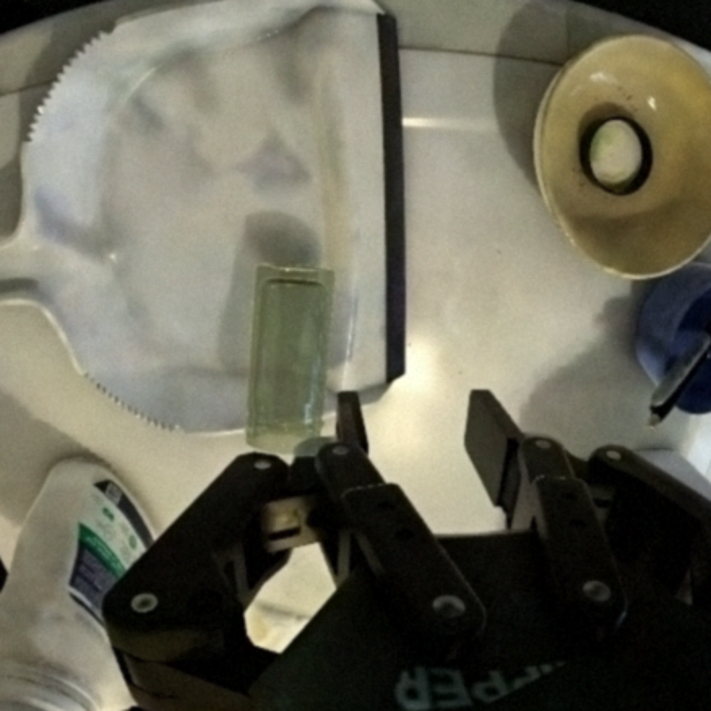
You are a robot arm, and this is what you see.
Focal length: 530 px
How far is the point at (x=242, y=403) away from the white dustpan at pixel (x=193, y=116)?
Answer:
17.5 cm
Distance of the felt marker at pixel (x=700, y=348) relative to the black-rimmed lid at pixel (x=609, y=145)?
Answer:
15.3 cm
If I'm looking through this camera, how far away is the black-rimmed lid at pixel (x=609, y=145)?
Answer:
29.5 cm
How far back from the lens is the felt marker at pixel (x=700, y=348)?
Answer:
32.8 cm
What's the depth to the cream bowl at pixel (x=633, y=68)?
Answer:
26.7 cm
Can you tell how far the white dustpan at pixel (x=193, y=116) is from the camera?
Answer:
26.7 cm
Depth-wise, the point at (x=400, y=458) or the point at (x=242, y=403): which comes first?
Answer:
the point at (x=242, y=403)
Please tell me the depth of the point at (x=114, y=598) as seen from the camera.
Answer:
7.4 cm
